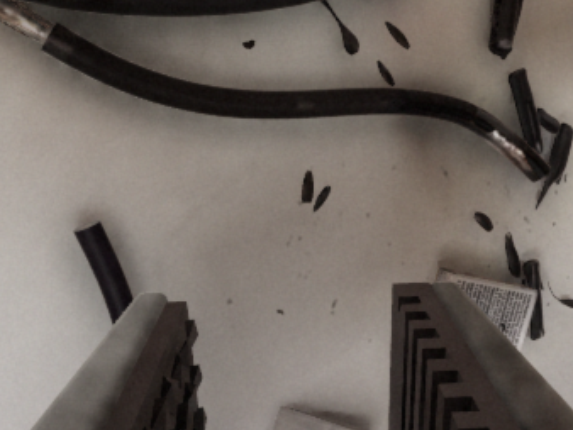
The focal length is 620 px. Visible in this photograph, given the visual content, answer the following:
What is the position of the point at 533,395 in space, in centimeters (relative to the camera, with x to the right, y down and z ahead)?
(1.8, 1.3, 4.2)

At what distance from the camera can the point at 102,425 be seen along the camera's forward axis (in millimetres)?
42

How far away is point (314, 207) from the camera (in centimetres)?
12.9

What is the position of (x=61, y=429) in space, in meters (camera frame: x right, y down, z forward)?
(-0.015, 0.015, 0.041)

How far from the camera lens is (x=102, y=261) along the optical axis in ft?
0.35

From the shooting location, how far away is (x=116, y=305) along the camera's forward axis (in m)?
0.11

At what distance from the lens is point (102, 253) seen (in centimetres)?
10.7

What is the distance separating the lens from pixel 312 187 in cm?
12.7

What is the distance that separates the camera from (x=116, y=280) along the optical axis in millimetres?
108

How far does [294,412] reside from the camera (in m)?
0.13

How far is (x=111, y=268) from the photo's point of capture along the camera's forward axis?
0.354ft

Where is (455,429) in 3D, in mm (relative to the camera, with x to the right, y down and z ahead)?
(11, 14, 39)
